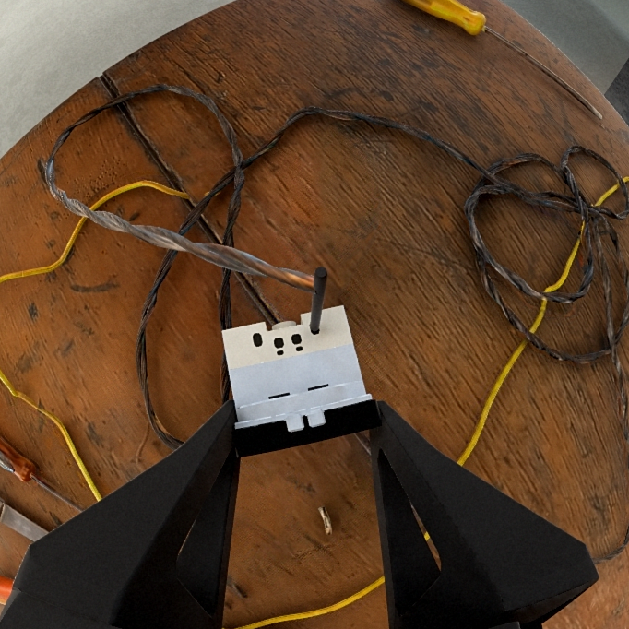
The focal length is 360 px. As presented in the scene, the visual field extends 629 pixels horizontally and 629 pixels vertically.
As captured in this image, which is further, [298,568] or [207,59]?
[207,59]

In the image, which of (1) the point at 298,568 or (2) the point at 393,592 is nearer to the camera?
(2) the point at 393,592

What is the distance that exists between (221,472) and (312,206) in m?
0.13

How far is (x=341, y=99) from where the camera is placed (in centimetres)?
18.7

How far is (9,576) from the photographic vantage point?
13.4 cm

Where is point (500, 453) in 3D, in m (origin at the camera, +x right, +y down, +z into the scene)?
(0.099, 0.072, 0.163)

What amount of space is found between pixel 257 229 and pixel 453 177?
11.2 cm

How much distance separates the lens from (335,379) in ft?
0.33

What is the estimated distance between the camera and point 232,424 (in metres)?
0.09

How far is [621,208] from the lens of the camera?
19.0cm

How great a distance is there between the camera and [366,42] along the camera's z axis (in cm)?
19.6

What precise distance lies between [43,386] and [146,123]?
0.17 meters

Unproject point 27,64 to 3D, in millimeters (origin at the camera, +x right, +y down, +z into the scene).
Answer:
(-1314, -1176, 990)

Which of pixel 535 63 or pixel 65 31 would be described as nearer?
pixel 535 63

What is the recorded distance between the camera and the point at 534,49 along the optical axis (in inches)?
8.22

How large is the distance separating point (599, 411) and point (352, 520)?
164 mm

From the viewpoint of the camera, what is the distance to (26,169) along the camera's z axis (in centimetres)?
17.3

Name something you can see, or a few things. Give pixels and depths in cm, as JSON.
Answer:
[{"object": "yellow handled screwdriver", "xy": [436, 6], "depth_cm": 19.0}, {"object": "dark twisted cable", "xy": [220, 255], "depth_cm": 8.5}, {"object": "yellow wire", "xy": [27, 273], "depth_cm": 14.4}]
